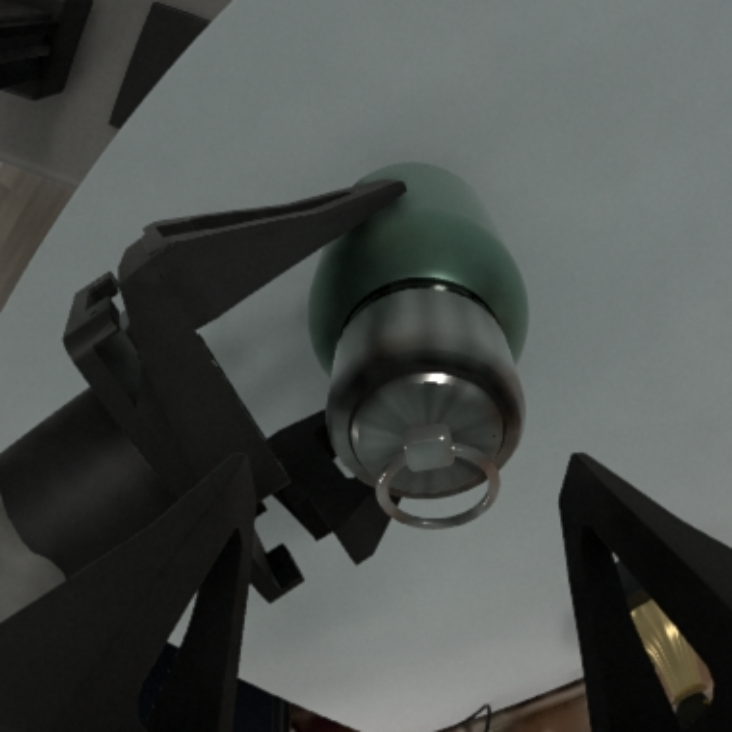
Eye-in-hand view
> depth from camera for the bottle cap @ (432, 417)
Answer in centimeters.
11.6 centimeters
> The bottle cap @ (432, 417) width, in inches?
1.7 inches
